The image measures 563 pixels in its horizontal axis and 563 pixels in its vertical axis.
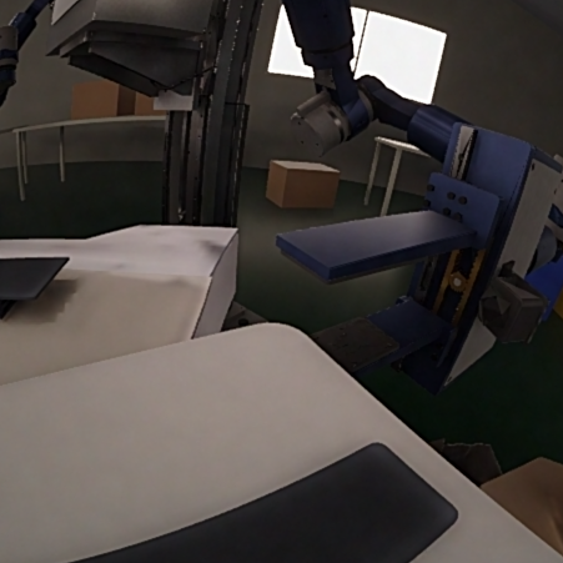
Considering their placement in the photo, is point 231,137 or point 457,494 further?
point 231,137

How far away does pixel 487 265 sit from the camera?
143 millimetres

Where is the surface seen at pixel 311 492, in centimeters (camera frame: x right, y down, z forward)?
(0.5, 4.7, 6.5)

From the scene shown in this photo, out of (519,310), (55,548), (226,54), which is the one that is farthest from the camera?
(226,54)

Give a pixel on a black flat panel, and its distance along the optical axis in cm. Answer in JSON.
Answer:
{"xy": [18, 272], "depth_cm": 12.6}

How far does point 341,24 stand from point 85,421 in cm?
35.7

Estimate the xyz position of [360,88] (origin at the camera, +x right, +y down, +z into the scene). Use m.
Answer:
(0.089, -0.245, 0.369)

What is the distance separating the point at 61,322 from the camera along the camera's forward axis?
0.12 meters

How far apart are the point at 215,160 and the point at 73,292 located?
54.4 cm

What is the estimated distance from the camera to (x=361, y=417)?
0.09 meters

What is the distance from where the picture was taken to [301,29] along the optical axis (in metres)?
0.27

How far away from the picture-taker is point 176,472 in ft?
0.23

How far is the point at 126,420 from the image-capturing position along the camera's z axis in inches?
3.18

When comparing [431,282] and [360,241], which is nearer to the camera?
[360,241]

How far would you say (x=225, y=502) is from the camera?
63 millimetres

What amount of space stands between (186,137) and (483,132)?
1.995 feet

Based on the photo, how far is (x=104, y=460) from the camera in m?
0.07

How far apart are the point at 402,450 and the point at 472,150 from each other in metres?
0.14
